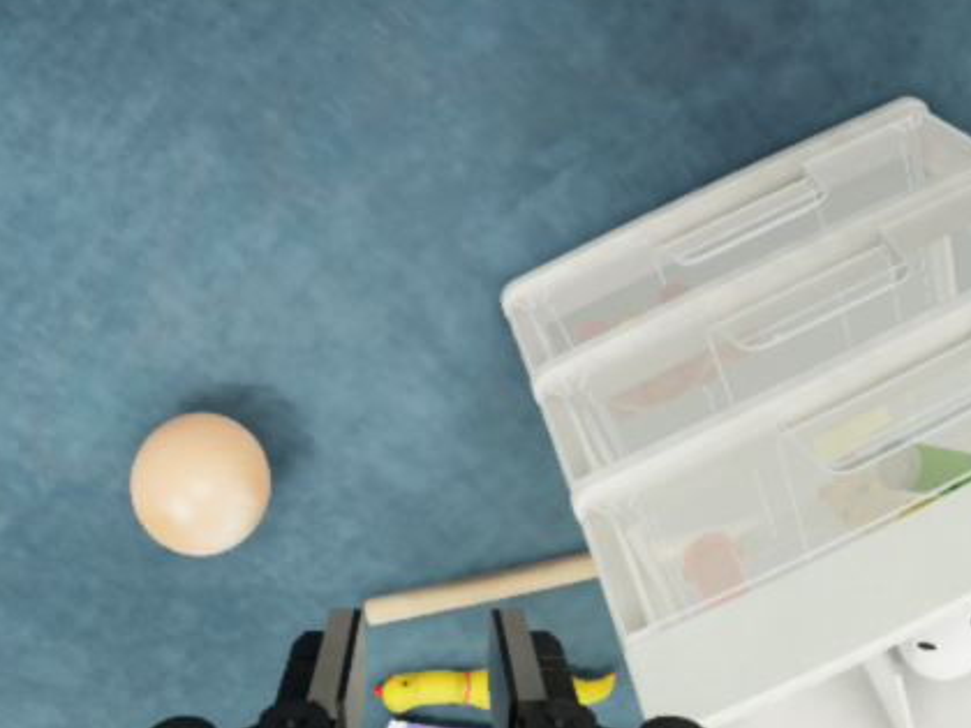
Prompt: Looking at the orange ball @ (190, 486), how wide is it?
Response: Around 5.9 centimetres.

Prompt: Which object lies further away from the lens, the yellow rubber chicken @ (451, 687) or the orange ball @ (190, 486)?
Response: The yellow rubber chicken.

